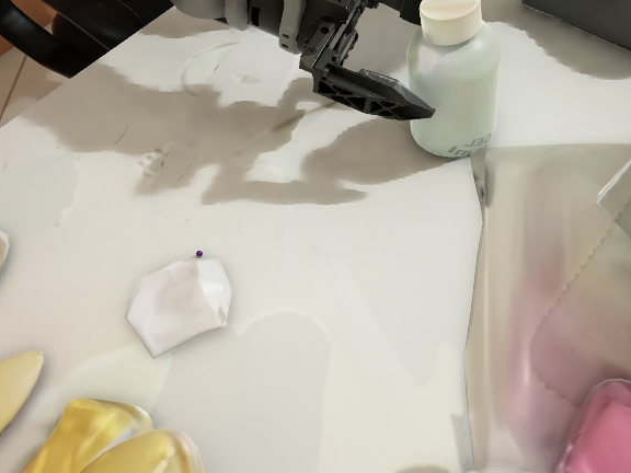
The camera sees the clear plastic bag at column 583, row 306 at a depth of 16 inches.
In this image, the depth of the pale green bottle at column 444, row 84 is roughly 18 inches.
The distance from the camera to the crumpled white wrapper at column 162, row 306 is 18 inches.
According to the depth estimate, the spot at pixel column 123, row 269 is 20 inches from the camera.
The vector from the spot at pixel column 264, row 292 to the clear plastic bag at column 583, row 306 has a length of 8 inches.
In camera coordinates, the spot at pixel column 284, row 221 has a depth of 20 inches.
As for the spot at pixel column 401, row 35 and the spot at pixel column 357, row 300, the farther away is the spot at pixel column 401, row 35.
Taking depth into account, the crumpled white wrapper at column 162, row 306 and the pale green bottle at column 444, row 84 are 9 inches apart.
